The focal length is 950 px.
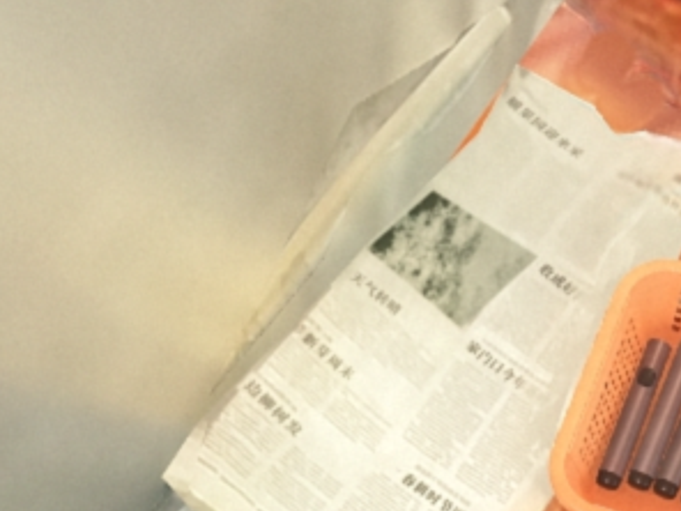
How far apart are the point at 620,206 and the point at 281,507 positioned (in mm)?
417

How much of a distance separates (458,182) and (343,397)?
23.6 centimetres

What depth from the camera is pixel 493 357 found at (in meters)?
0.803

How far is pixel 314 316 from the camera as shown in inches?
32.32

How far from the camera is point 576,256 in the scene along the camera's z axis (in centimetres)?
85.0

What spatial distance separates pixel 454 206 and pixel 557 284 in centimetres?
12.0

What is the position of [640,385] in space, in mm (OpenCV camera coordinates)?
(261, 112, 797)

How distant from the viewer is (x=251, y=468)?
0.757 m

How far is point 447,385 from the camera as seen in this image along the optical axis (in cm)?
79.1

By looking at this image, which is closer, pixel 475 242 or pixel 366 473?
pixel 366 473

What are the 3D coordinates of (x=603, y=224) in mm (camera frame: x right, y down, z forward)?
(244, -30, 867)

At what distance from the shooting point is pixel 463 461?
0.759 m

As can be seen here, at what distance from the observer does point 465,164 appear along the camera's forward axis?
89.5 cm

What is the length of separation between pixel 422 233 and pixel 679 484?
1.032 ft

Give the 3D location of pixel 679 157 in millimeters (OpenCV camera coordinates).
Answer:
(328, -96, 904)

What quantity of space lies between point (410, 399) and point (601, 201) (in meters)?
0.270

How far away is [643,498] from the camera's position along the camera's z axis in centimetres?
76.8

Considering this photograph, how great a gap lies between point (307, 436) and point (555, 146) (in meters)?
0.370

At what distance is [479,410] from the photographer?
78.0 centimetres
